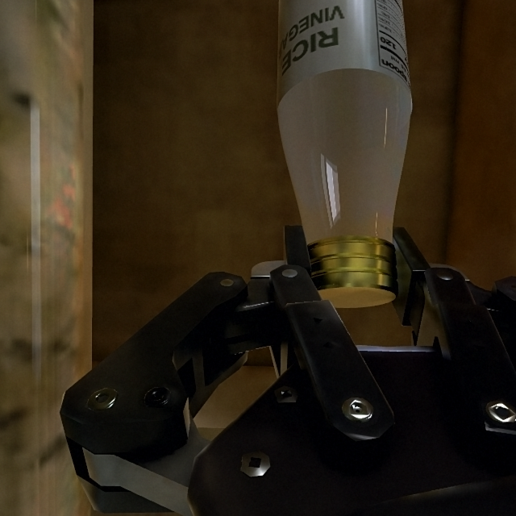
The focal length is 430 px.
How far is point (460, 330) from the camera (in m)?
0.10
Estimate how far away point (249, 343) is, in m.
0.13
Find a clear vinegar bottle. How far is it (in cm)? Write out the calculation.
Position in the image: (359, 138)
Endpoints: (278, 122), (409, 122)
Size in pixels = 409 − 278 = 131 px
Physical size ≈ 5.0 cm
Depth = focal length × physical size / size in pixels = 430 × 5.0 / 131 = 16.4 cm
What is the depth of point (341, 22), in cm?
16.0
